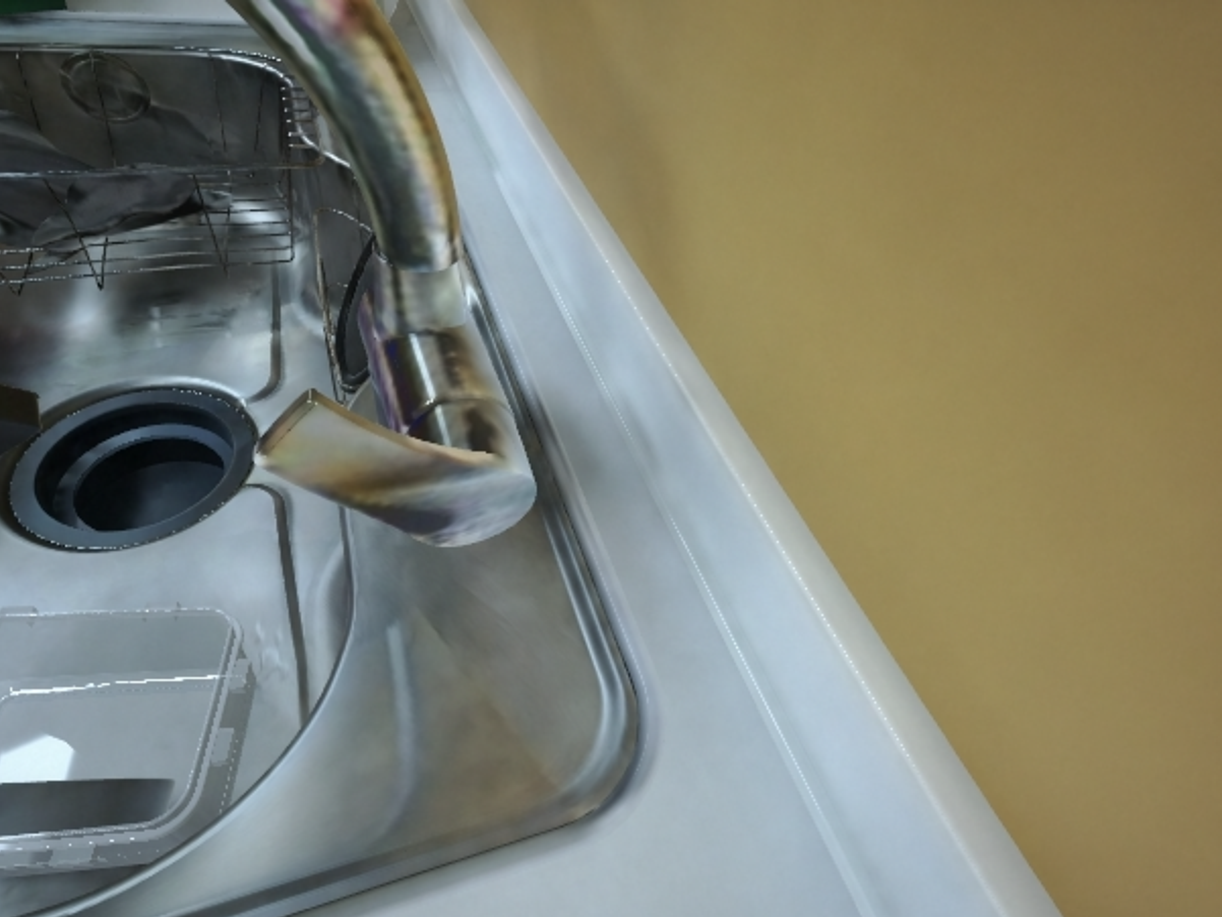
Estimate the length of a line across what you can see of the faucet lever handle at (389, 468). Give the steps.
Actual span ~ 8.8 cm
Edges: (254, 460), (532, 477)
Span in the image = sqrt((532 - 254)**2 + (477 - 460)**2) = 279 px
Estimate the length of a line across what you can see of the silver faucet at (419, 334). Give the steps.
Actual span ~ 5.0 cm
Edges: (364, 346), (473, 323)
Span in the image = sqrt((473 - 364)**2 + (346 - 323)**2) = 111 px
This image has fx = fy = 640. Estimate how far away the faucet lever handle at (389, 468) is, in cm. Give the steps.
Distance = focal length * actual span / span in the image = 640 * 8.8 / 279 = 20.2 cm
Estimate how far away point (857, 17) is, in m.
0.181
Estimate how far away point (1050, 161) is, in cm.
13.9
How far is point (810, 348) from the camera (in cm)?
22.2
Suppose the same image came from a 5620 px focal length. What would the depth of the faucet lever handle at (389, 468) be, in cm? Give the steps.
Distance = focal length * actual span / span in the image = 5620 * 8.8 / 279 = 177.3 cm
